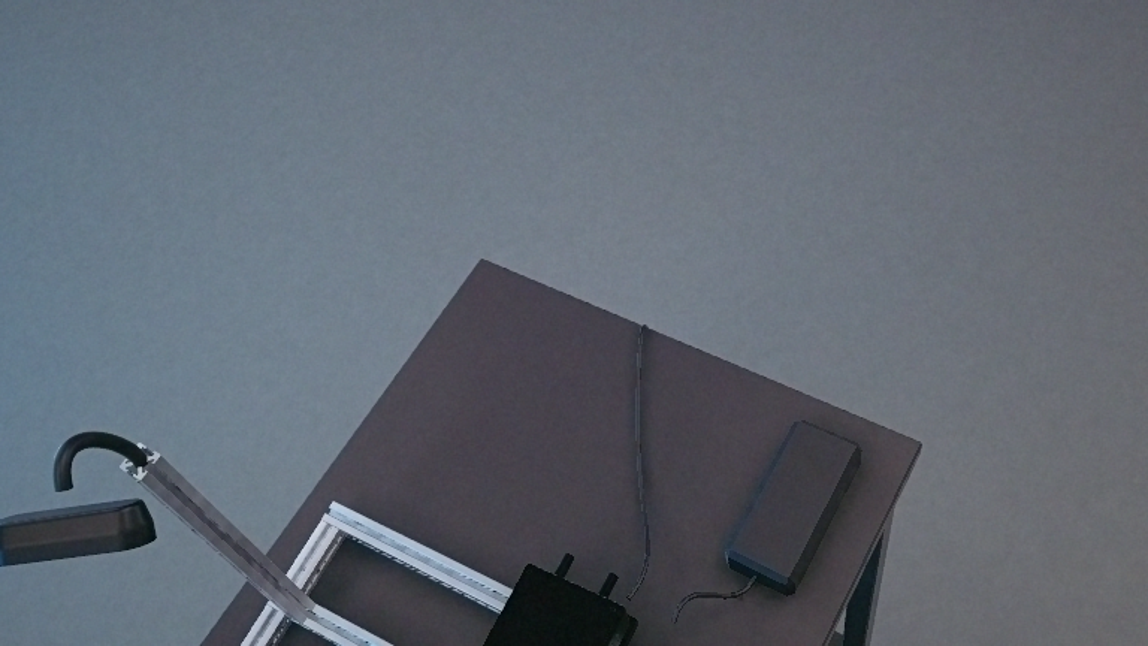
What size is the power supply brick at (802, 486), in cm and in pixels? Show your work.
Real size ~ 14.0 cm
Opposite edges: (757, 576), (830, 432)
Size in pixels = sqrt((830 - 757)**2 + (576 - 432)**2) = 161 px
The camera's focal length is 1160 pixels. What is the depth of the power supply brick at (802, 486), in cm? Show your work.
Distance from the camera = focal length * real size / size in pixels = 1160 * 14.0 / 161 = 100.9 cm
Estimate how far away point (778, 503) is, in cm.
95.8
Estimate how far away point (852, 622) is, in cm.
135.7
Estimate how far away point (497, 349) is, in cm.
112.5
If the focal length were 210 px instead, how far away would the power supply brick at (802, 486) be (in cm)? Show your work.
Distance from the camera = focal length * real size / size in pixels = 210 * 14.0 / 161 = 18.3 cm
